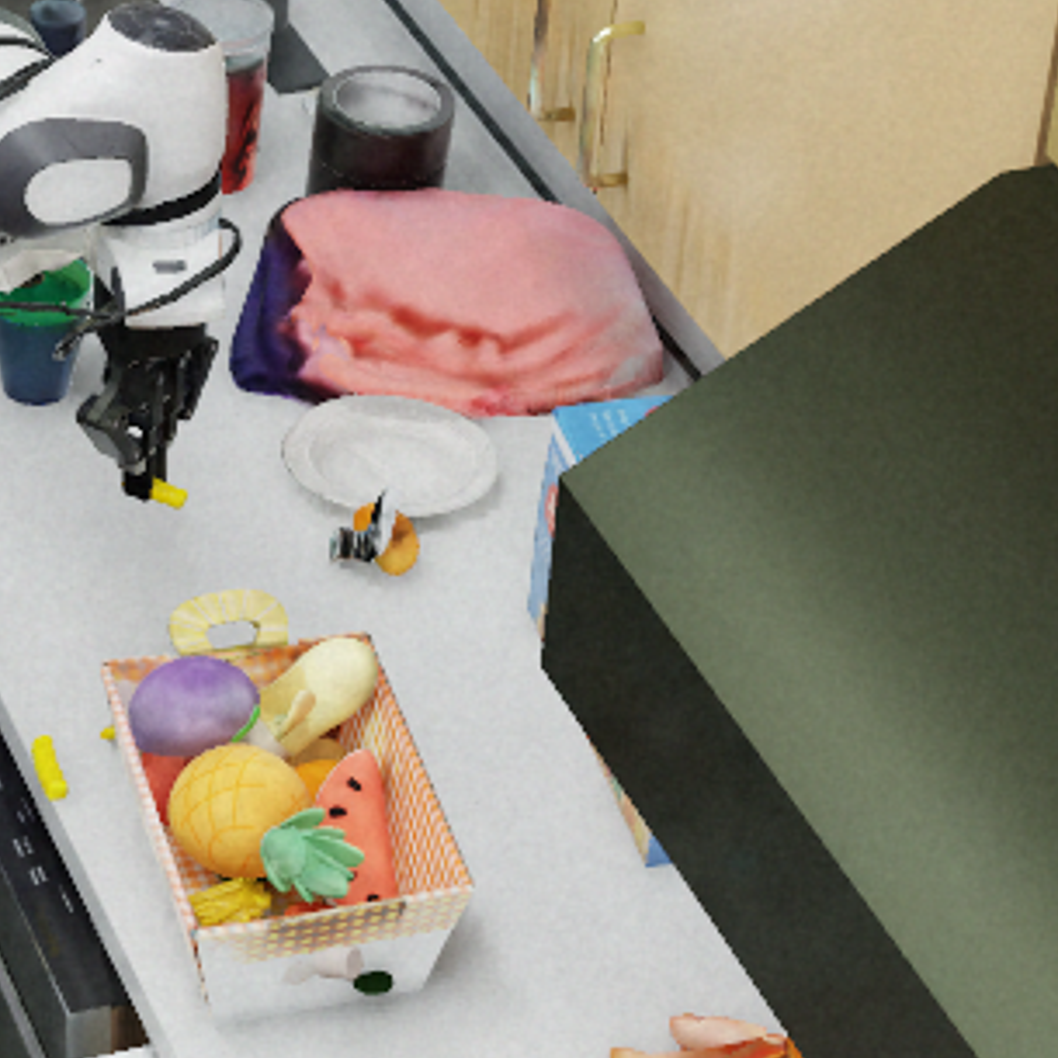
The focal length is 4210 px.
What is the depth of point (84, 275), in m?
3.144
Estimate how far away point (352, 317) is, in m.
3.223
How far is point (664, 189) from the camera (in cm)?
241.5
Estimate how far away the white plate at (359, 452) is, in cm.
309.5
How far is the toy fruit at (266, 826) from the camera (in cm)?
260.4
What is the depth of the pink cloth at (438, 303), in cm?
323.6
